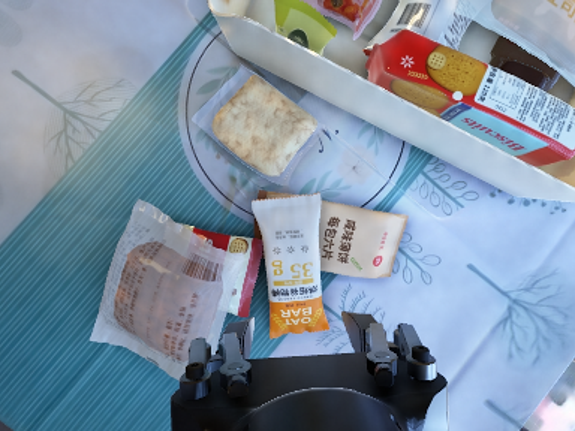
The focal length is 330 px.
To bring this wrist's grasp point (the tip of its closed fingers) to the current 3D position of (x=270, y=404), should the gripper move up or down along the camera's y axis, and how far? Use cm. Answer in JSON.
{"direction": "up", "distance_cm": 2.1}

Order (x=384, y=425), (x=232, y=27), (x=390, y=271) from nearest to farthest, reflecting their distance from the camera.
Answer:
1. (x=384, y=425)
2. (x=232, y=27)
3. (x=390, y=271)

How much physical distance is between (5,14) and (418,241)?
1.315 feet

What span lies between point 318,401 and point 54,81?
332mm

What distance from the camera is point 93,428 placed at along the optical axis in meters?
0.292

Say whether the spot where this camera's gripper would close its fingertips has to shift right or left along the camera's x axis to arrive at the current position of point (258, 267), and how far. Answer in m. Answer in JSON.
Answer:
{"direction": "left", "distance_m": 0.032}

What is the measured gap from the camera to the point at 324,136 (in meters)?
0.294

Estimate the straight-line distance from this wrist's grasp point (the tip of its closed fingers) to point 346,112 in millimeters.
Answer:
181

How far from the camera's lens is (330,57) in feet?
0.957

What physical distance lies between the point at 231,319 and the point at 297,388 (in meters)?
0.193

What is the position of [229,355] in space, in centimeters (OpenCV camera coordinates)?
(-2.1, 5.2, 12.6)

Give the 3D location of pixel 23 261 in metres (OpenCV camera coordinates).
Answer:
(-0.218, 0.038, 0.292)

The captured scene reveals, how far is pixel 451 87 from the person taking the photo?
232 mm

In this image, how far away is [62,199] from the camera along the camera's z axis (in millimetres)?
292

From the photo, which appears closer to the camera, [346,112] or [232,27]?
[232,27]

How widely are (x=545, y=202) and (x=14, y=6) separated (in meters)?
0.495

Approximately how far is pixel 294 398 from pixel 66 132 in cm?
30.2

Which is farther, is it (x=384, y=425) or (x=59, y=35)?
(x=59, y=35)

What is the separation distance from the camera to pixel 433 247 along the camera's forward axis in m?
0.295

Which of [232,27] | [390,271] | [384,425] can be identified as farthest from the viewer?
[390,271]

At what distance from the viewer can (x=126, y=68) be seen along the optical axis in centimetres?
29.3

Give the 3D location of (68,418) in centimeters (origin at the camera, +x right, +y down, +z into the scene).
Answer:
(-18.3, 17.0, 29.2)

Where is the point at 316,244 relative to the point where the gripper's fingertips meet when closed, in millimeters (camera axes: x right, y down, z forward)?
(16, -47, 35)

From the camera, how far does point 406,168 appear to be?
0.968ft

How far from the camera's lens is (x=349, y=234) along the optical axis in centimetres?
27.9

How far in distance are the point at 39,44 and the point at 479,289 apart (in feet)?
1.438
